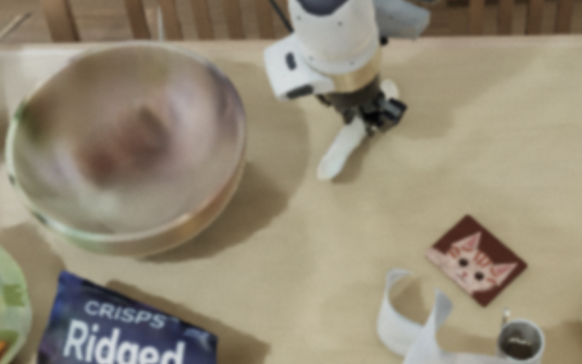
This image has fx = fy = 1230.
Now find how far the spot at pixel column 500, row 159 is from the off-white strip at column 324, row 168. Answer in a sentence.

They're about 0.22 metres apart.

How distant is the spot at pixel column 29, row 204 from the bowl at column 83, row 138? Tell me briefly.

Roughly 0.17 metres.

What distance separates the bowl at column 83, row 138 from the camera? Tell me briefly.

Roughly 1.56 metres from the viewpoint.

